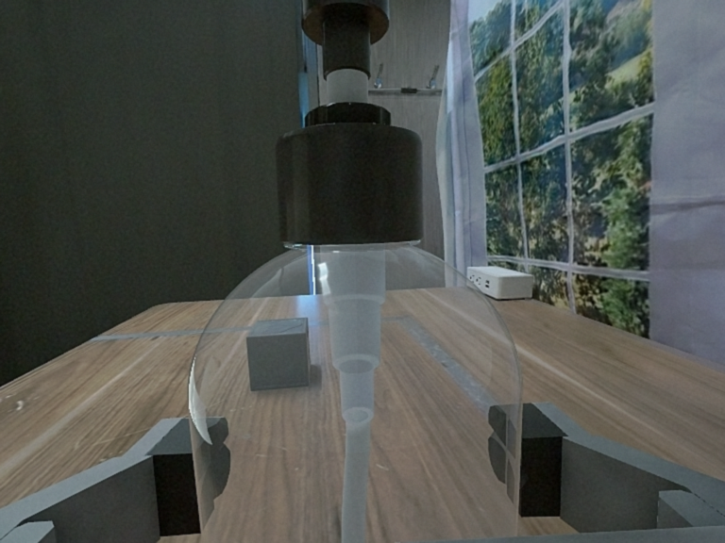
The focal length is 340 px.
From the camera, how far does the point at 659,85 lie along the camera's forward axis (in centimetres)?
38.9

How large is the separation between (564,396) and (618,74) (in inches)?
16.37

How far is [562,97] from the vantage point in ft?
1.720

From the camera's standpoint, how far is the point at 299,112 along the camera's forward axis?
5.809 feet

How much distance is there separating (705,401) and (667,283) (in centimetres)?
16.6

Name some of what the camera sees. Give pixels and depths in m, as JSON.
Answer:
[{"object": "dispenser bottle", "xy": [424, 385], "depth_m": 0.046}, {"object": "white power outlet box", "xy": [495, 287], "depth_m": 0.639}]

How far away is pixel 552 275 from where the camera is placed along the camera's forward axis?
1.940ft

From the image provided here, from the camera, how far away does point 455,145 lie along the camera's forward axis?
86.4 centimetres

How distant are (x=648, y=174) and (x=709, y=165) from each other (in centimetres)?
6.5

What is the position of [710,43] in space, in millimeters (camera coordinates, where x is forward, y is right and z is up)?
(339, 347, 228)

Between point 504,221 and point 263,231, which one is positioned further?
point 263,231

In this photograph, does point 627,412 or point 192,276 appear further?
point 192,276

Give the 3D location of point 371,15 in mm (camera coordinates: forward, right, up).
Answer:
(64, 2, 48)

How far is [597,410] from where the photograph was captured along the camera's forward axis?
0.275 metres

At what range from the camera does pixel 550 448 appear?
7.0 centimetres

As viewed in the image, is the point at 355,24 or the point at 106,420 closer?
the point at 355,24

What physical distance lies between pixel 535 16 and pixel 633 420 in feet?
2.065

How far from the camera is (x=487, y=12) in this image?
2.346 feet
